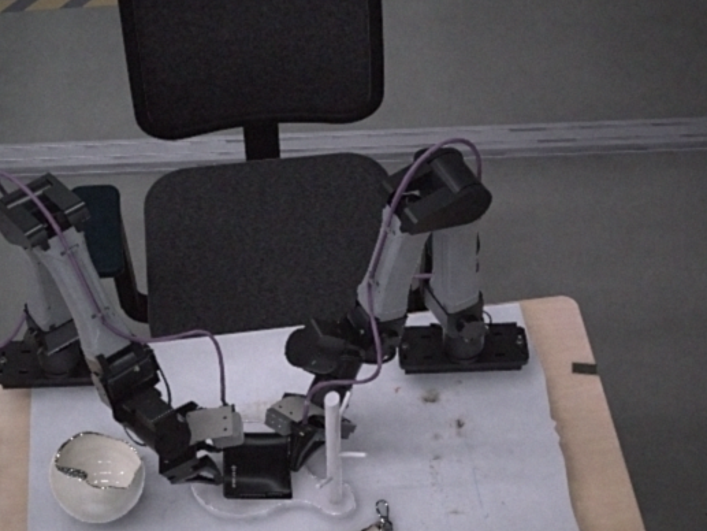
how far the white peg stand at [320, 497] from the white bowl at [116, 479]
Use feet. Round it.
=> About 1 ft.
depth of the point at [283, 3] relative to the white peg stand at [320, 497], how much more
Use feet. Round it.
=> About 2 ft.
Would you say the white bowl at [116, 479] is behind the point at [242, 285], depth-wise, from the camera's view?
=> No.
From this vantage point, how far off is the point at [54, 311]? Use feet. Round it.
=> About 7 ft.
between the point at [208, 430] and the point at [178, 211] which is further from camera
=> The point at [178, 211].
Checking: how far is the point at [204, 413] from my camera right now? Use feet. Round it.
=> About 7 ft.
